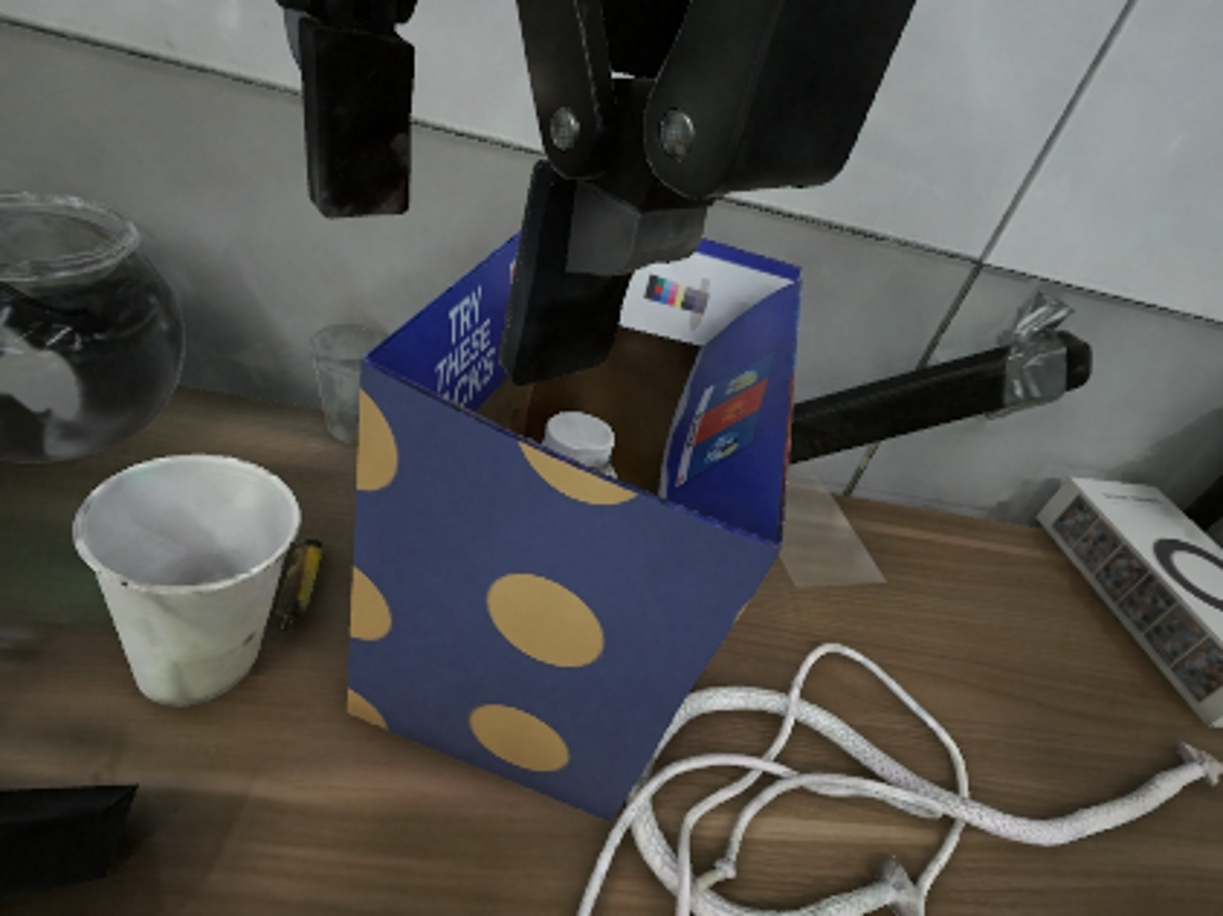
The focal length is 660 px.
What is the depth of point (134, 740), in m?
0.335
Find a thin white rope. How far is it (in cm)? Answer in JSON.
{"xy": [896, 795], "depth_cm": 38.1}
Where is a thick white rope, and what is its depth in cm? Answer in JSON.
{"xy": [960, 810], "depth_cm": 39.5}
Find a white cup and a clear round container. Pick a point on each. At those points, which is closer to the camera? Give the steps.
White cup: at (157, 560), depth ≈ 35.8 cm
Clear round container: at (94, 343), depth ≈ 40.9 cm
Depths: 35.8 < 40.9
Closer: white cup
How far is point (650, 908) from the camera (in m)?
0.332
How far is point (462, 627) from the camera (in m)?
0.296
